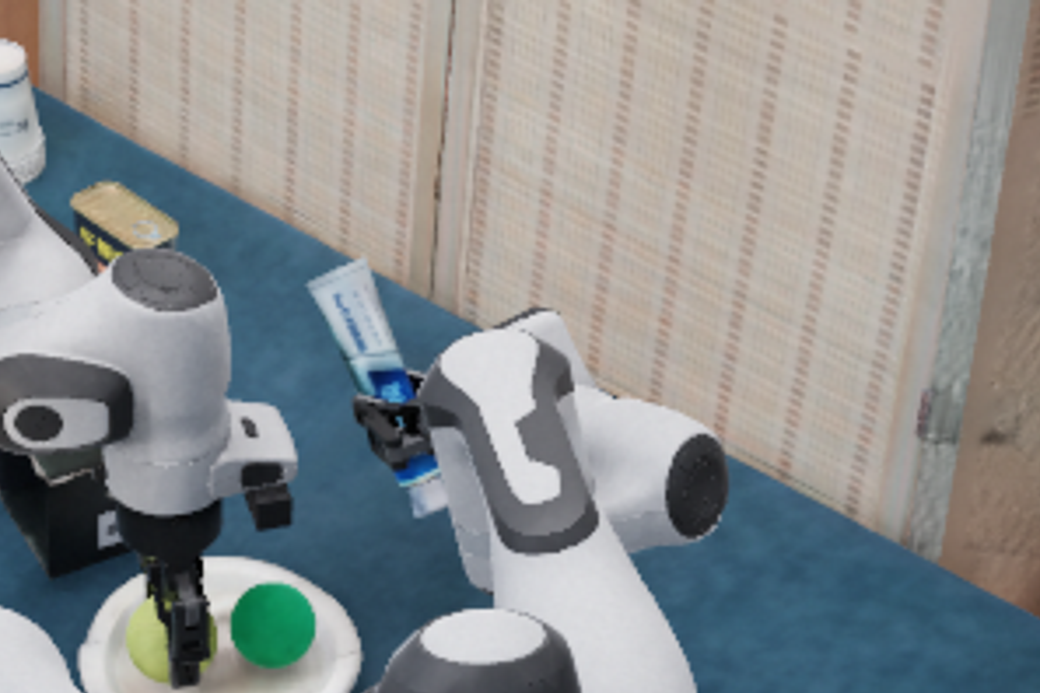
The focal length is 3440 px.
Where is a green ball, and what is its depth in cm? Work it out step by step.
Pixel: (278, 642)
Edges: (273, 581), (273, 668)
Apparent size = 668 − 581 = 87 px
Actual size ≈ 6.3 cm
Depth = focal length × actual size ÷ apparent size = 3440 × 6.3 ÷ 87 = 249.1 cm
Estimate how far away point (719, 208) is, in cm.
263.6
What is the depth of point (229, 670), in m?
2.521
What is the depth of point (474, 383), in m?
2.174
